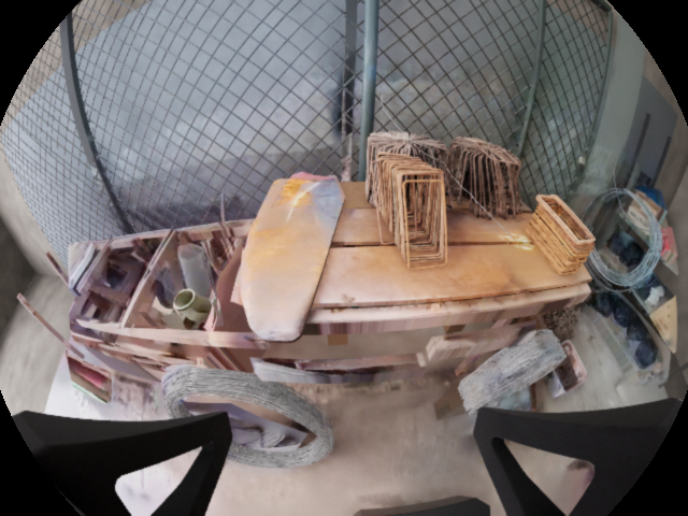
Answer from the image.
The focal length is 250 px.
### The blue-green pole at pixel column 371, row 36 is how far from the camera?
57.1 cm

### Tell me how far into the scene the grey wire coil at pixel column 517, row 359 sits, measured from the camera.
59.9 cm

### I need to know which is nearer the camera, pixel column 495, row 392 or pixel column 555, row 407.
Pixel column 495, row 392

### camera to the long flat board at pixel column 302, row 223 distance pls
66.4 cm

